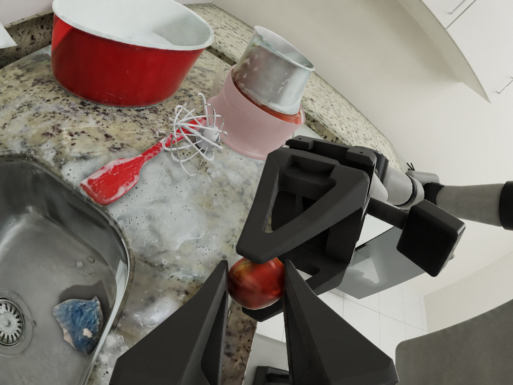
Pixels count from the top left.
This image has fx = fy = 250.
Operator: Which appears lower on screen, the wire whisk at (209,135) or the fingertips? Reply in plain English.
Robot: In the picture, the fingertips appear lower than the wire whisk at (209,135).
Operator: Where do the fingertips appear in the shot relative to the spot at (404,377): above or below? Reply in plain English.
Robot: The fingertips appear above the spot at (404,377) in the shot.
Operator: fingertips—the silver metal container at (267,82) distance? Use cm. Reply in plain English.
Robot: Straight-line range from the fingertips to the silver metal container at (267,82): 36.5 cm.
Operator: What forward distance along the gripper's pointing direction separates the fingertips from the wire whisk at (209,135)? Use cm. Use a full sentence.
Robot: Projected onto the approach axis, the distance from the fingertips to the wire whisk at (209,135) comes to 30.2 cm.
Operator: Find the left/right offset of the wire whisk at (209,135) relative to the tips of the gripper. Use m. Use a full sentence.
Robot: The lateral move that lines the hand up with the wire whisk at (209,135) is 0.078 m left.
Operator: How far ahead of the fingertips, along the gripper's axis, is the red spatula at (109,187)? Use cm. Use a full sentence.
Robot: Only counting the approach direction, the red spatula at (109,187) is forward of the fingertip plane by 15.0 cm.
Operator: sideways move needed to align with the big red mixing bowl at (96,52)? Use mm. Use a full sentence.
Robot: With respect to the gripper tips, the lateral displacement of the big red mixing bowl at (96,52) is 219 mm left.
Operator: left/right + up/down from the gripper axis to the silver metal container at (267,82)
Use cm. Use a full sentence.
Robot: To center the silver metal container at (267,82) on the tool axis, the gripper moves 2.0 cm right and 6.1 cm up.
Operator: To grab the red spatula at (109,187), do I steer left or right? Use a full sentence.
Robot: To grasp the red spatula at (109,187), the jaws have to slide left.
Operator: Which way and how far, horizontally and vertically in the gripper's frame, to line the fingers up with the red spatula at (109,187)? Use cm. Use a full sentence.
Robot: The sideways and vertical offset from the gripper's axis to the red spatula at (109,187) is 18.2 cm left and 3.4 cm down.
